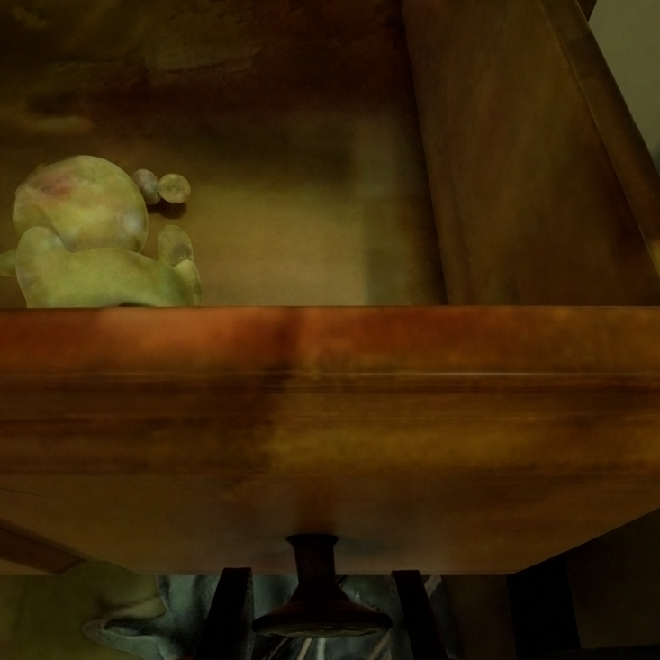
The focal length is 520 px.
Please say whether the rounded toy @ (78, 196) lies to the right of the robot's hand.

No

Along the approach axis only, how far from the fingertips to the rounded toy? Roughly is fine.

The forward offset of the rounded toy from the gripper's fingertips along the approach axis is 0.06 meters.

wrist view, fingers at the rounded toy, up or down?

To point right at the rounded toy, the image-frame shift for the gripper is up.

